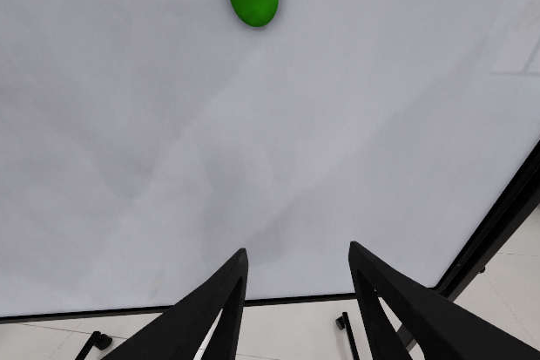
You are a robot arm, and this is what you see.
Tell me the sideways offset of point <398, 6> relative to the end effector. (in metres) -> right by 0.070 m
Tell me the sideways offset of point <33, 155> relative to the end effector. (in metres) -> left by 0.228 m
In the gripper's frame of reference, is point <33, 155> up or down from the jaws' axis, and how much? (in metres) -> up by 0.030 m
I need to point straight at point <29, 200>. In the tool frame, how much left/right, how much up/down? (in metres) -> left by 0.265 m, then down by 0.016 m
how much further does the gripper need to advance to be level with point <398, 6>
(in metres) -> 0.094 m
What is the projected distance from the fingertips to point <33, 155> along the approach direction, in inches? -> 3.6 in
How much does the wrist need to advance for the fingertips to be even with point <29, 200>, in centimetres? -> 9.5 cm
